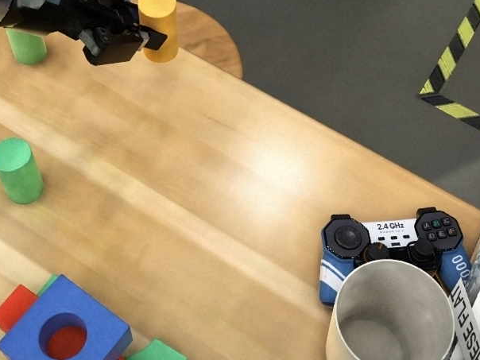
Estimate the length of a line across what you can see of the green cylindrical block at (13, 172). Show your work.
True size ≈ 3.8 cm
Edge pixels: (0, 179), (36, 162)
Apparent size = √((36 − 0)² + (179 − 162)²) = 40 px
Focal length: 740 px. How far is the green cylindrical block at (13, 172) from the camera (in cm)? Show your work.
Depth = focal length × true size / apparent size = 740 × 3.8 / 40 = 70.3 cm
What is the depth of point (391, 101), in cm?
212.0
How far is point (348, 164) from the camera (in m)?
0.807
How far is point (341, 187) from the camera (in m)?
0.791
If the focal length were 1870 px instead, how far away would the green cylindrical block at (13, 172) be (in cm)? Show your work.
Depth = focal length × true size / apparent size = 1870 × 3.8 / 40 = 177.7 cm
